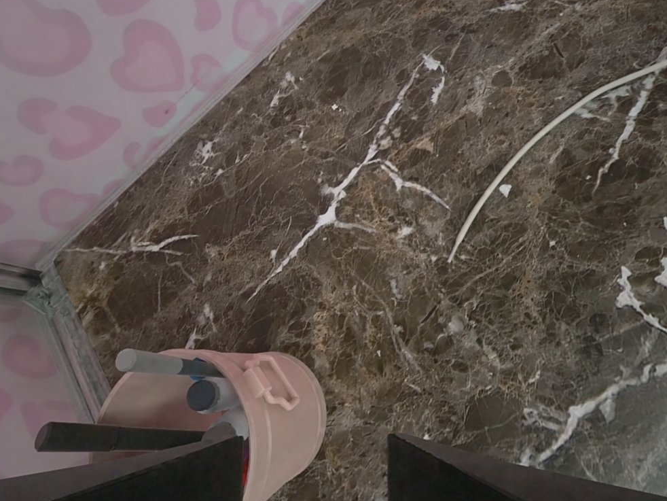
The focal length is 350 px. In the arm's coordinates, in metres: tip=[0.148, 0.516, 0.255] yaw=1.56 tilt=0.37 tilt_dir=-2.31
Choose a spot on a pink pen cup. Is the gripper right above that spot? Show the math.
Pink pen cup: at (290, 415)
Spot straight below the gripper: (400, 389)
Gap right in the picture ≈ -0.056 m
Gap up in the picture ≈ -0.010 m
Picture right, in the arm's axes = (cos(yaw), sin(yaw)) = (cos(1.56), sin(1.56)) = (0.011, 1.000)
Picture up, in the arm's axes = (-sin(yaw), cos(yaw)) = (-1.000, 0.011)
Move = gap right × picture right + gap up × picture up = -0.056 × (0.011, 1.000) + (-0.010) × (-1.000, 0.011) = (0.009, -0.056) m
New position = tip + move = (0.148, 0.516) + (0.009, -0.056) = (0.157, 0.460) m
Distance to move = √(0.009² + (-0.056)²) = 0.057 m
Lined up (within 0.02 m)? 0.057 ≥ 0.02, so no
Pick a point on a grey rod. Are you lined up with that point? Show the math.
Grey rod: at (153, 363)
Spot straight below the gripper: (400, 389)
Gap right in the picture ≈ -0.068 m
Gap up in the picture ≈ 0.021 m
Picture right, in the arm's axes = (cos(yaw), sin(yaw)) = (cos(1.56), sin(1.56)) = (0.011, 1.000)
Picture up, in the arm's axes = (-sin(yaw), cos(yaw)) = (-1.000, 0.011)
Move = gap right × picture right + gap up × picture up = -0.068 × (0.011, 1.000) + 0.021 × (-1.000, 0.011) = (-0.022, -0.068) m
New position = tip + move = (0.148, 0.516) + (-0.022, -0.068) = (0.126, 0.448) m
Distance to move = √((-0.022)² + (-0.068)²) = 0.071 m
Lined up (within 0.02 m)? 0.071 ≥ 0.02, so no
